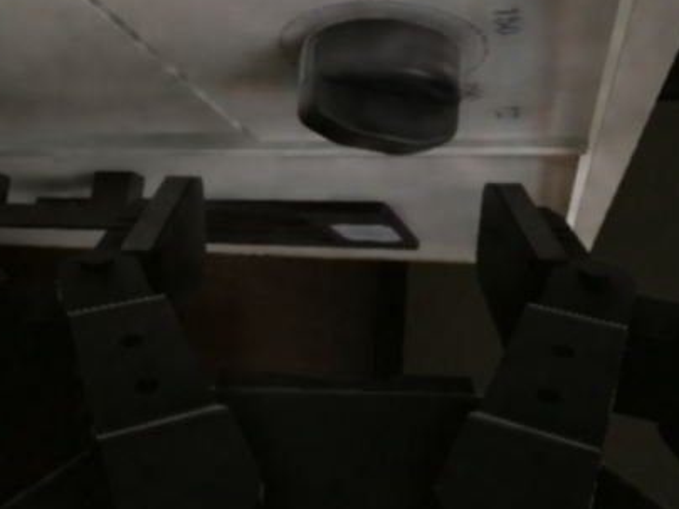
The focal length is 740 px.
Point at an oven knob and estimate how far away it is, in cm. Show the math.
Location: (394, 103)
Opposite edges: (299, 77), (462, 93)
Size in the image = sqrt((462 - 299)^2 + (93 - 77)^2) = 164 px
Real size: about 3.9 cm
Depth = focal length * real size / size in the image = 740 * 3.9 / 164 = 17.6 cm
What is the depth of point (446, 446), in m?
0.078
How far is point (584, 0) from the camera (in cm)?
15.6
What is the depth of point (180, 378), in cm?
7.9
